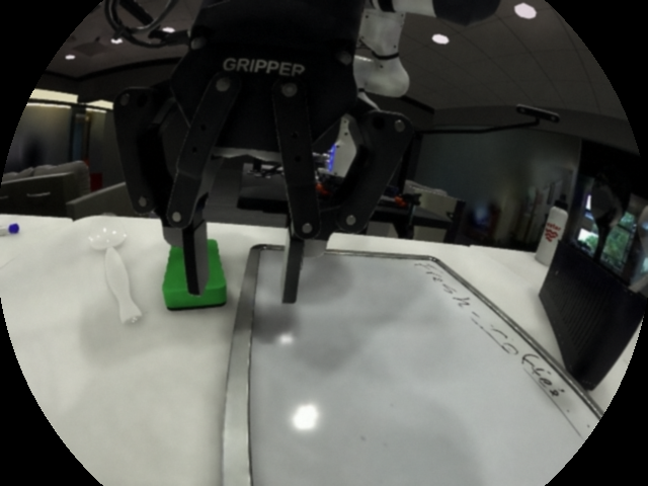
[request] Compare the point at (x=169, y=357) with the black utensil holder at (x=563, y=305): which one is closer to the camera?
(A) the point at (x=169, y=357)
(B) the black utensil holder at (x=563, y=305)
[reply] A
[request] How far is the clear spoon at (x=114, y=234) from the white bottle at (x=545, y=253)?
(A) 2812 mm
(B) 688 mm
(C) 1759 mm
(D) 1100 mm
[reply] D
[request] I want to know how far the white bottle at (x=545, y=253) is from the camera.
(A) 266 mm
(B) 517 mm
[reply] B
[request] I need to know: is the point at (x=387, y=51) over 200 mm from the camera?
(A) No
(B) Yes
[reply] B
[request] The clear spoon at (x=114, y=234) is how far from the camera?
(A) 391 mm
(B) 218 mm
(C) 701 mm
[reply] B
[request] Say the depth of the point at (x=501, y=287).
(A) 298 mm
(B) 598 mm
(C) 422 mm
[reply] A
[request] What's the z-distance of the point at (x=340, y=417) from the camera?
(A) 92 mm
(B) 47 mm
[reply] A
